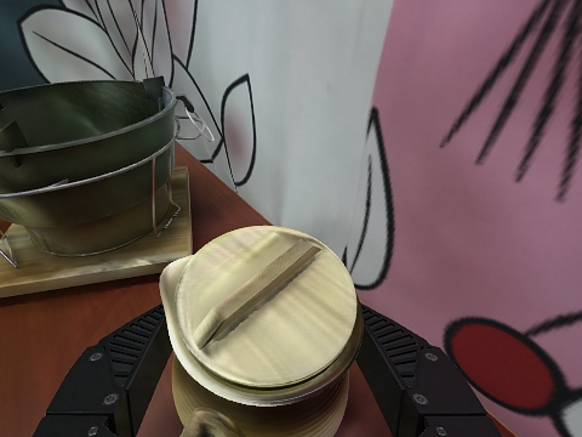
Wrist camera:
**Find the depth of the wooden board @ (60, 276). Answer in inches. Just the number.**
9.8

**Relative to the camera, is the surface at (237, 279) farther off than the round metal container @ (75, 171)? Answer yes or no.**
no

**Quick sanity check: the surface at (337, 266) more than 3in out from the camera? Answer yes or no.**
yes

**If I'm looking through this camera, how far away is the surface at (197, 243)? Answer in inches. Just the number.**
13.5

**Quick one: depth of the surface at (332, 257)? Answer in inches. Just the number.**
6.7

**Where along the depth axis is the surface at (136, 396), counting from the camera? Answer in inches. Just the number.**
4.2

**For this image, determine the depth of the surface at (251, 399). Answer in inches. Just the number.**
4.5

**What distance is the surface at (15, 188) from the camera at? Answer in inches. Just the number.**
7.6

